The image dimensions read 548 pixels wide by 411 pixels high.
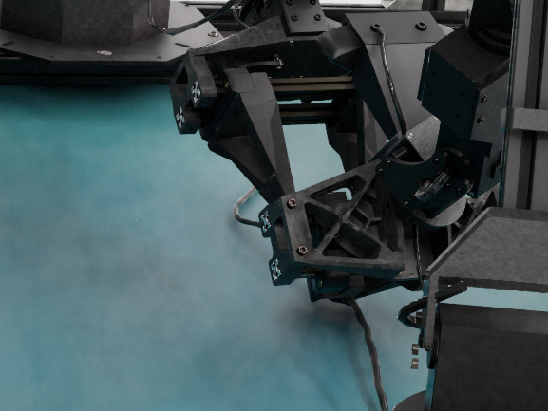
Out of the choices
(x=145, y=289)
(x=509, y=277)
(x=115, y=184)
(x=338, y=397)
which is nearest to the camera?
(x=509, y=277)

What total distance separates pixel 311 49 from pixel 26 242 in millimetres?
218

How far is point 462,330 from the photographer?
143.1cm

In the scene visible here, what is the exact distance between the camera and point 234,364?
182.5 centimetres

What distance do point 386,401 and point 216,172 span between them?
0.417 meters

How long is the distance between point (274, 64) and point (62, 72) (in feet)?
1.312

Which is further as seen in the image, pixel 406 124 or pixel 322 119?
pixel 322 119

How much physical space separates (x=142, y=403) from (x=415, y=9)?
84.3 cm

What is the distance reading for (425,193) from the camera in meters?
1.729

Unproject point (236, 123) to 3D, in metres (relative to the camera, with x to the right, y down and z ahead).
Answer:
(-0.023, -0.050, 1.942)

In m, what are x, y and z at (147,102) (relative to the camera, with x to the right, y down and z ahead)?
(-0.092, -0.075, 2.291)

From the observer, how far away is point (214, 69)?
1.962 meters

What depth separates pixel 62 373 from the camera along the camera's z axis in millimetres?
1786

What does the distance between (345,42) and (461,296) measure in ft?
0.740

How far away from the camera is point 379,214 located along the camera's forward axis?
1.829 metres

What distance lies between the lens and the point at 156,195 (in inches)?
82.53

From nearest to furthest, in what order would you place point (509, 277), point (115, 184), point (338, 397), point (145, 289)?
point (509, 277) < point (338, 397) < point (145, 289) < point (115, 184)

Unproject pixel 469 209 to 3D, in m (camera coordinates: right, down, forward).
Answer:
(0.115, 0.002, 1.849)

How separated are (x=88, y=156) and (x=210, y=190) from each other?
3.86 inches

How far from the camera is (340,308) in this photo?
1928mm

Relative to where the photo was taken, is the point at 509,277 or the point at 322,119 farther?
the point at 322,119

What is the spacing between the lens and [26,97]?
2.274 meters
